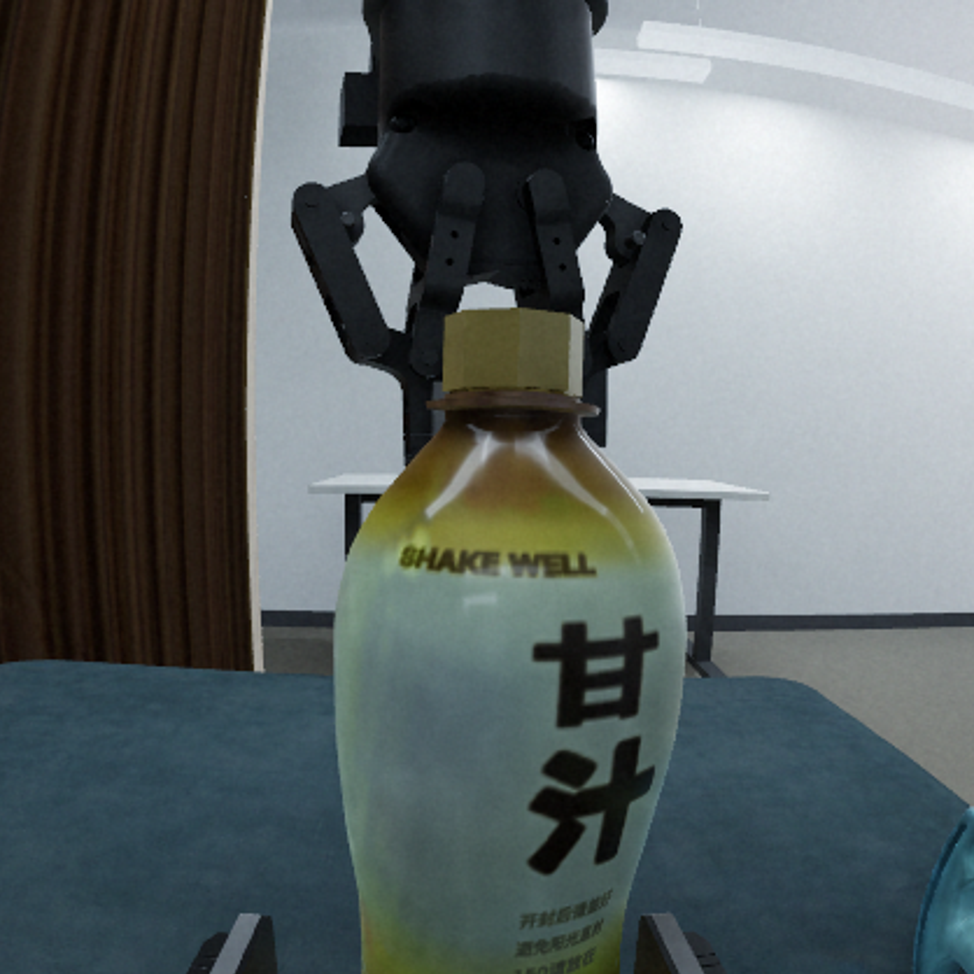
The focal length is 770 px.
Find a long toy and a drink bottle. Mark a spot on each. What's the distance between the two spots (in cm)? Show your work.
Long toy: pixel (937, 965), depth ≈ 20.9 cm
Drink bottle: pixel (495, 774), depth ≈ 12.0 cm
Offset in the image plane ≈ 19.8 cm
Depth offset = 20.9 - 12.0 = 8.9 cm
Straight-line distance = √(offset in the image plane² + depth offset²) = √(19.8² + 8.9²) = 21.7 cm
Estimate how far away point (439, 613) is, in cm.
12.1
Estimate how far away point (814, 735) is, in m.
0.477
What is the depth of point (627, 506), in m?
0.129
